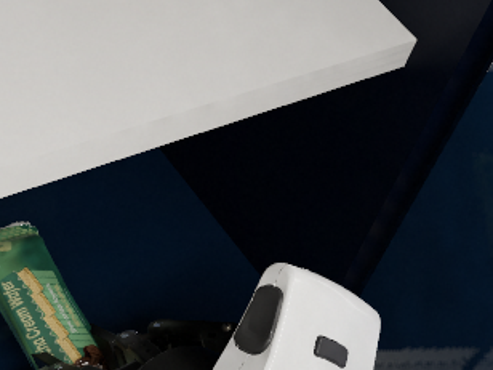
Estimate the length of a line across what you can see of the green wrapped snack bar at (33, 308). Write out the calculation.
Actual size ≈ 4.0 cm
Opposite edges: (8, 323), (68, 290)
Size in pixels = √((68 - 8)² + (323 - 290)²) = 68 px
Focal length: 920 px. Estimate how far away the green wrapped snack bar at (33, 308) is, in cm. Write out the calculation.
Depth = focal length · actual size / size in pixels = 920 · 4.0 / 68 = 54.1 cm
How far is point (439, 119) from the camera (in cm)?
50.1
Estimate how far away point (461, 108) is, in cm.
49.7
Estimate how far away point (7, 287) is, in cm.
54.0
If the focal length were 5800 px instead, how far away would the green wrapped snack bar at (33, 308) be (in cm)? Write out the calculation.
Depth = focal length · actual size / size in pixels = 5800 · 4.0 / 68 = 341.2 cm
